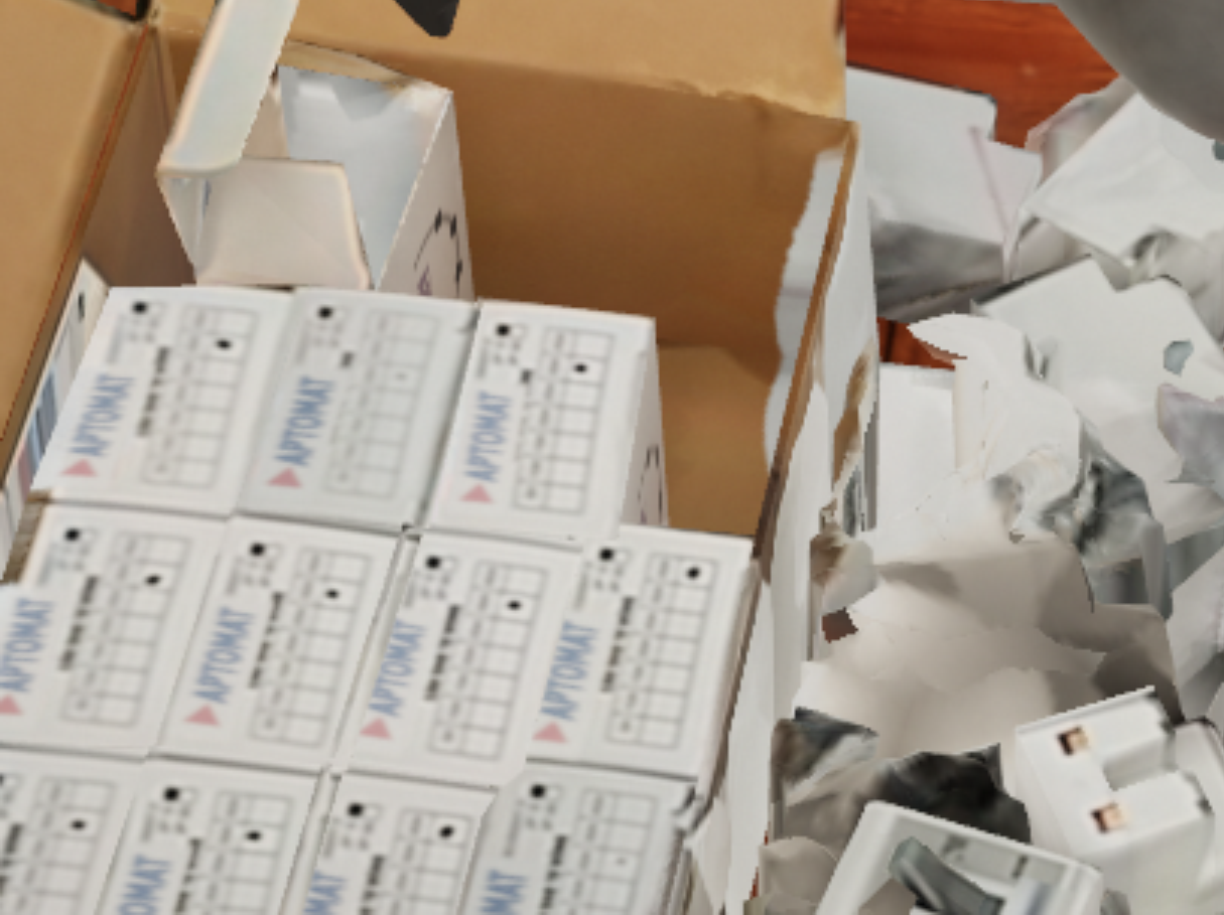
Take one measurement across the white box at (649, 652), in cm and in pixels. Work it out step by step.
True size ≈ 3.1 cm
Endpoints: (559, 637), (724, 666)
Apparent size = √((724 − 559)² + (666 − 637)²) = 168 px
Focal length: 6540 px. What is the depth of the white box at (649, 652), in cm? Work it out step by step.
Distance = focal length × true size / apparent size = 6540 × 3.1 / 168 = 120.7 cm
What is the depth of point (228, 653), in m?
1.200
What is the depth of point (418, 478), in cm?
122.6
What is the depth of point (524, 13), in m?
1.294
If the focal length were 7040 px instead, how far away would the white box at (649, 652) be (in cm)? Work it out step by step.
Distance = focal length × true size / apparent size = 7040 × 3.1 / 168 = 129.9 cm
